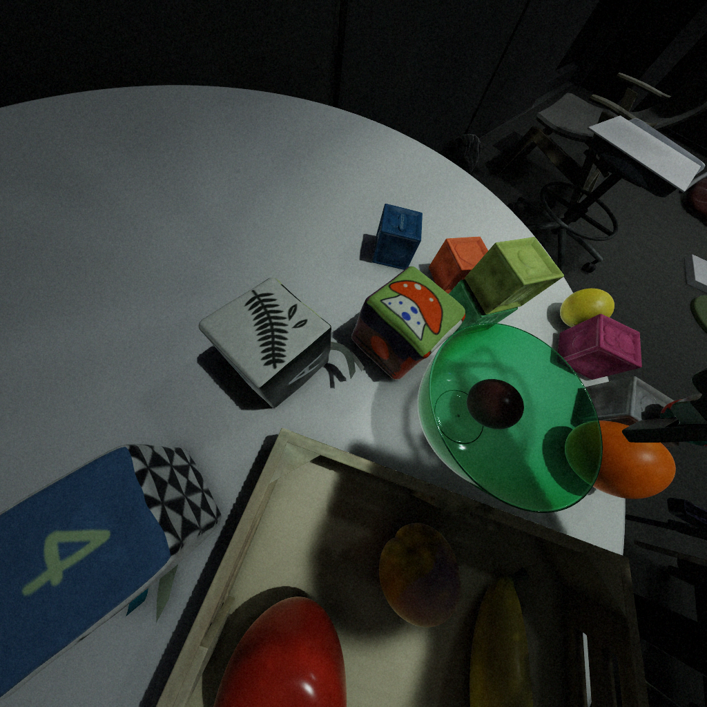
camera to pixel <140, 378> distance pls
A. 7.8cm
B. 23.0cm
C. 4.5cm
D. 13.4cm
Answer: B
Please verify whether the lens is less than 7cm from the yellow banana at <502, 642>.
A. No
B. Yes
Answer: A
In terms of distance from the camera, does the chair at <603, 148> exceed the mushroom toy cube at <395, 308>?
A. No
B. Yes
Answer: B
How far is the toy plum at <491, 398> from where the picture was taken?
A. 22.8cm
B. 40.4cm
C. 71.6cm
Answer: A
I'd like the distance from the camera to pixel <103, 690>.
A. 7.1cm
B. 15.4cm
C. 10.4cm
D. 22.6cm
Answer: B
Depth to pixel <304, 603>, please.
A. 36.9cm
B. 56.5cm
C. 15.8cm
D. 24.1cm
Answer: C
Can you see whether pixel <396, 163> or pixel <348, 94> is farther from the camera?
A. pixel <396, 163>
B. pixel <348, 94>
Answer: B
